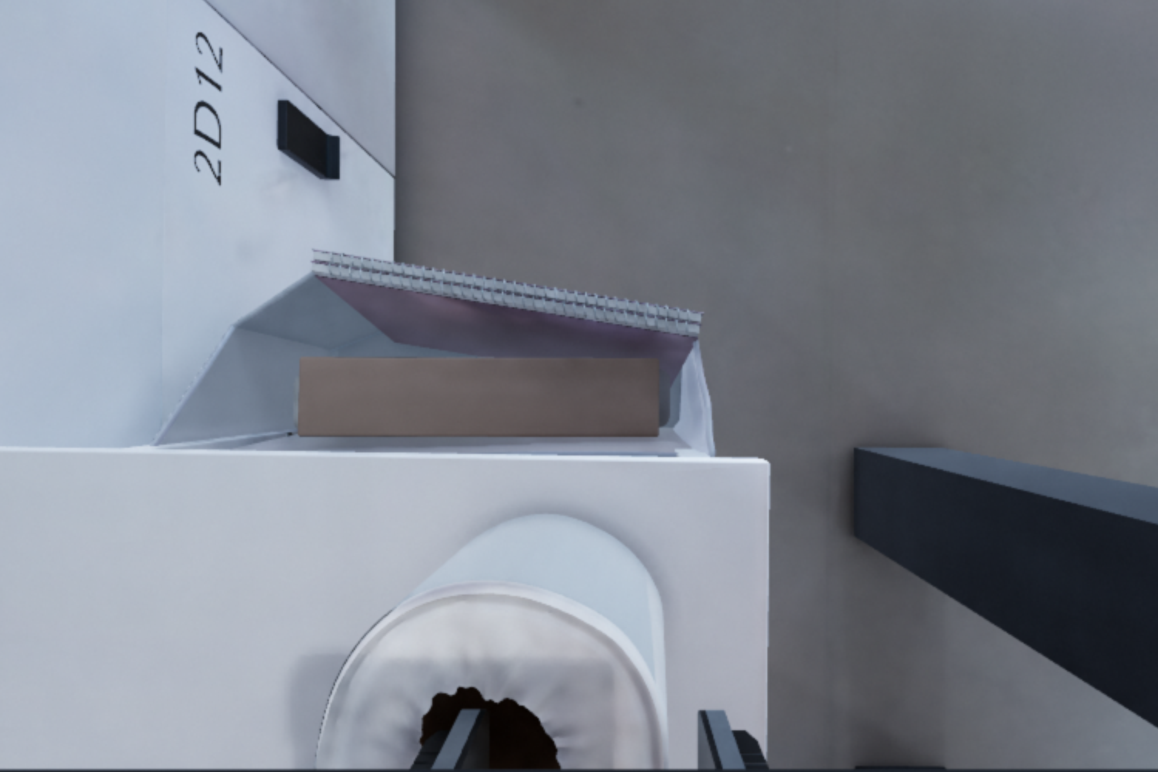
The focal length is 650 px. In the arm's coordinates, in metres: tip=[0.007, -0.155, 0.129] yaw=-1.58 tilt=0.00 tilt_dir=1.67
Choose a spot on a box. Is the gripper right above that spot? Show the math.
Box: pixel (595, 406)
Going straight down, the gripper lands at: (603, 612)
Error right in the picture ≈ -0.011 m
Error up in the picture ≈ 0.082 m
Picture right, in the arm's axes = (cos(yaw), sin(yaw)) = (cos(-1.58), sin(-1.58)) = (-0.009, -1.000)
Picture up, in the arm's axes = (-sin(yaw), cos(yaw)) = (1.000, -0.009)
Move = error right · picture right + error up · picture up = -0.011 · (-0.009, -1.000) + 0.082 · (1.000, -0.009) = (0.082, 0.010) m
Goal = tip + move = (0.007, -0.155) + (0.082, 0.010) = (0.089, -0.145) m
Distance to move = √(0.082² + 0.010²) = 0.083 m
Lined up (within 0.02 m)? 0.083 ≥ 0.02, so no
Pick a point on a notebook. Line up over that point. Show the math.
Notebook: pixel (514, 331)
Going straight down, the gripper lands at: (603, 612)
Error right in the picture ≈ -0.082 m
Error up in the picture ≈ 0.145 m
Picture right, in the arm's axes = (cos(yaw), sin(yaw)) = (cos(-1.58), sin(-1.58)) = (-0.009, -1.000)
Picture up, in the arm's axes = (-sin(yaw), cos(yaw)) = (1.000, -0.009)
Move = error right · picture right + error up · picture up = -0.082 · (-0.009, -1.000) + 0.145 · (1.000, -0.009) = (0.146, 0.081) m
Goal = tip + move = (0.007, -0.155) + (0.146, 0.081) = (0.153, -0.074) m
Distance to move = √(0.146² + 0.081²) = 0.167 m
Lined up before the move (within 0.02 m)? 0.167 ≥ 0.02, so no
